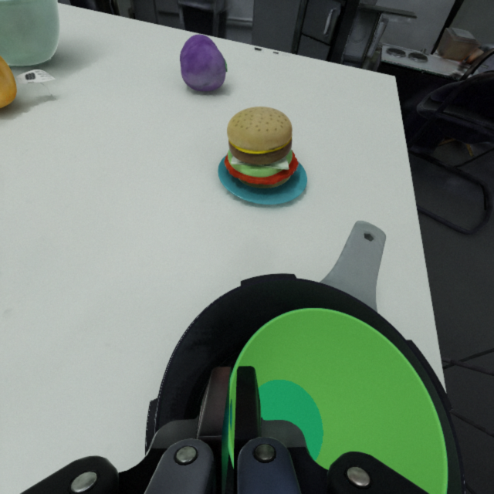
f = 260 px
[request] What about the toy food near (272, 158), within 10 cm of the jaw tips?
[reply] no
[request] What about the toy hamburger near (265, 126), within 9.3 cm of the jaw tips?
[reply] no
